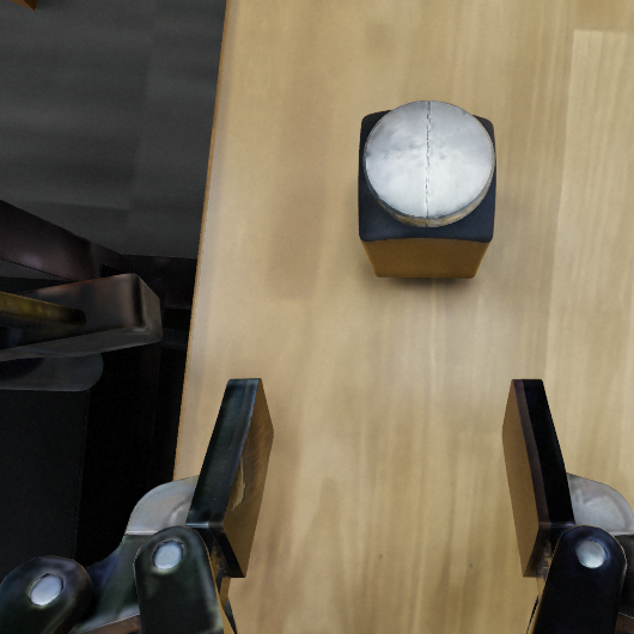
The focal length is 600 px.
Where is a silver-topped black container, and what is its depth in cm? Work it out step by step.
Pixel: (402, 194)
Edge pixels: (357, 189), (496, 189)
Span in the image = 496 − 357 = 139 px
True span ≈ 3.5 cm
Distance = focal length × true span ÷ span in the image = 600 × 3.5 ÷ 139 = 15.1 cm
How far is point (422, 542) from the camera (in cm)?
20.3
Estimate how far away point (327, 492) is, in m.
0.205
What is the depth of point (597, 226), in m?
0.208
